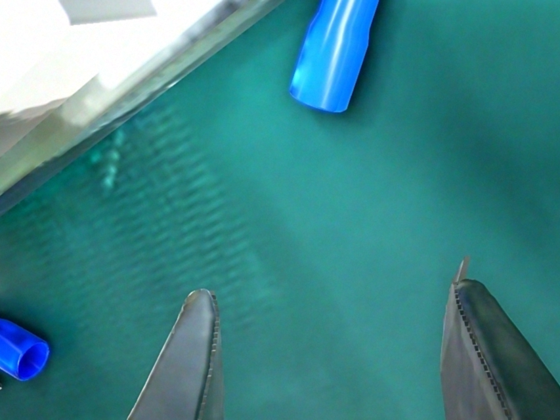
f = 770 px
Q: Please tell me the depth of the spot at pixel x=381, y=200 as seen from the camera.
A: 16.5 cm
Q: Compute the depth of the spot at pixel x=6, y=195 in camera coordinates.
A: 19.3 cm
Q: So how far away from us is the spot at pixel x=251, y=49 in this picture?
A: 16.8 cm
Q: Could you estimate how far the loose blue connector at x=317, y=73 is from the camera?
A: 14.9 cm
Q: Estimate the real-world distance between the spot at pixel x=167, y=413 and the loose blue connector at x=317, y=73.
A: 8.4 cm
Q: How far away from the viewer does the spot at pixel x=79, y=226 sit?
A: 20.4 cm
Q: Work out how far the spot at pixel x=251, y=49 is from the spot at pixel x=550, y=384.
A: 10.5 cm
Q: Tell me how far it is between the spot at pixel x=79, y=226 and the spot at pixel x=6, y=195.
A: 2.0 cm
